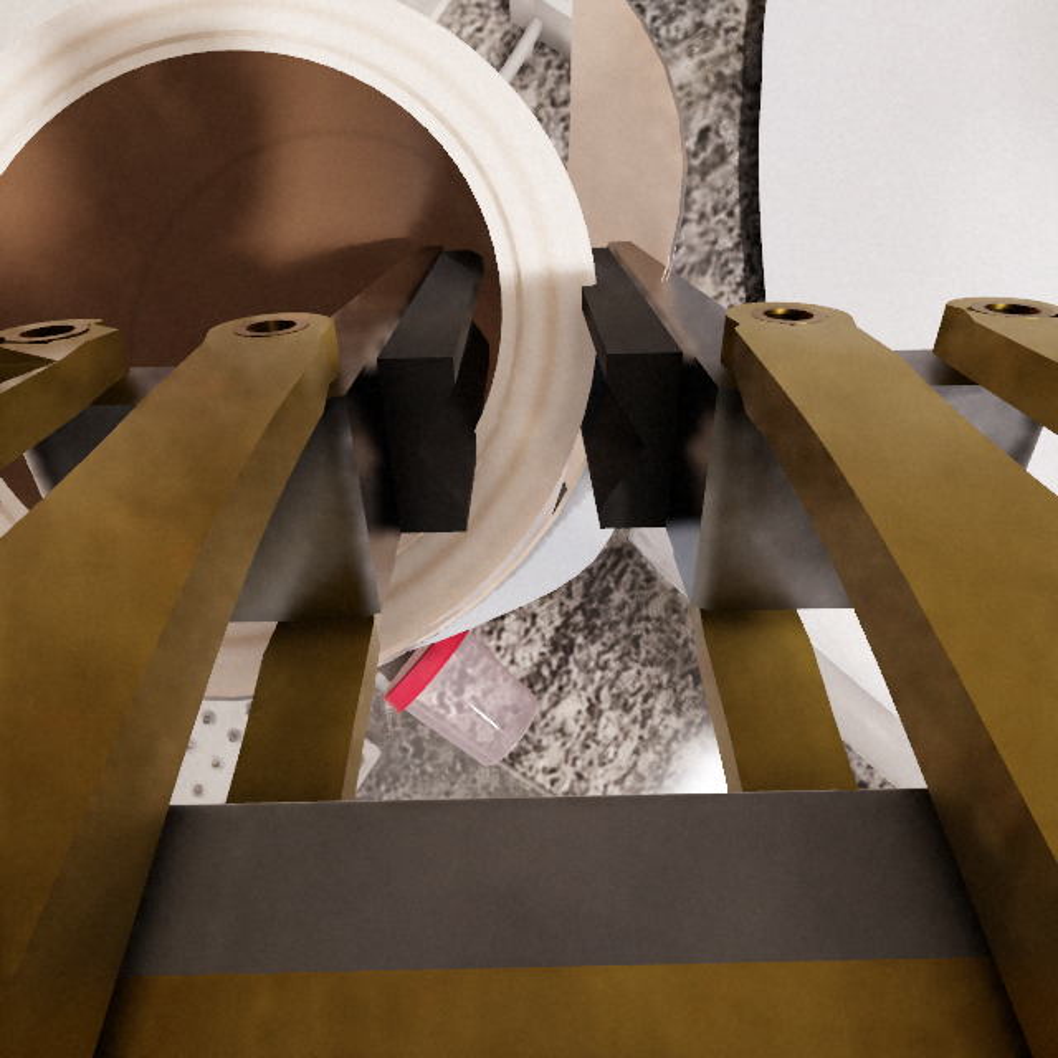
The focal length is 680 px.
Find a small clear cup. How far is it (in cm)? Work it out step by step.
Location: (476, 721)
Opposite edges: (439, 672), (520, 739)
Span in pixels = √((520 - 439)² + (739 - 672)²) = 105 px
Actual span ≈ 4.9 cm
Distance = focal length × actual span / span in pixels = 680 × 4.9 / 105 = 31.7 cm
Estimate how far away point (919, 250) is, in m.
0.35
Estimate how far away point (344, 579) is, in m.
0.06
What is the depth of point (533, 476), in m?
0.09
